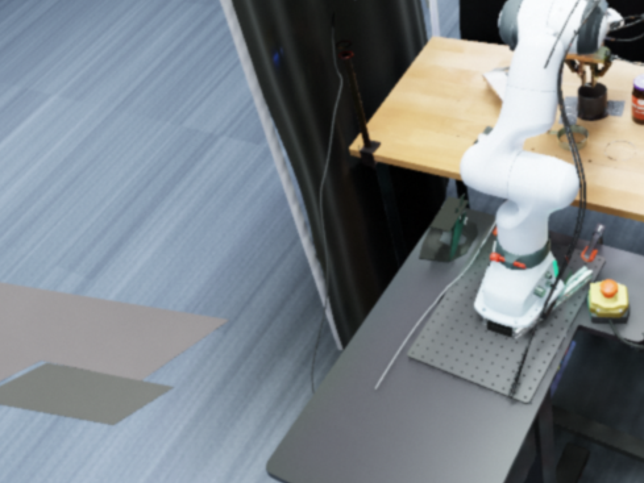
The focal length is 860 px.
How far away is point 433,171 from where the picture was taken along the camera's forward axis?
2508 millimetres

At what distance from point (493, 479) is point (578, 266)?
1.967 ft

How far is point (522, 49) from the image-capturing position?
1.77 metres

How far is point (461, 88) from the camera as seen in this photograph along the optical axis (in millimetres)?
2709

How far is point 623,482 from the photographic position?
266.6 cm

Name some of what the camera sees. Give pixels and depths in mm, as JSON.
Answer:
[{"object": "black bottle holder", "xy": [594, 109], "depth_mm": 2473}, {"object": "stop button", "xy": [607, 299], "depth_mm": 2019}]

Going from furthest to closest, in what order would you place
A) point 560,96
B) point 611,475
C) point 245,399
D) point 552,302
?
1. point 245,399
2. point 611,475
3. point 552,302
4. point 560,96

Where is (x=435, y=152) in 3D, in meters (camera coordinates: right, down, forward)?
(0.331, -0.263, 2.539)

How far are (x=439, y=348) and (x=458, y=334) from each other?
59 mm

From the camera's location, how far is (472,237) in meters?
2.30

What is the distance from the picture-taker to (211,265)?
11.920ft

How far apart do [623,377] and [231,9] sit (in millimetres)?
1757

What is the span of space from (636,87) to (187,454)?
188.3cm

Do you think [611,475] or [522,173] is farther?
[611,475]

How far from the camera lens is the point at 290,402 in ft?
10.14

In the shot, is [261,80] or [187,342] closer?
[261,80]

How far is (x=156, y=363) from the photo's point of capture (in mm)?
3330

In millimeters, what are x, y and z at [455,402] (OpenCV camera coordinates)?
(299, 362, 1989)
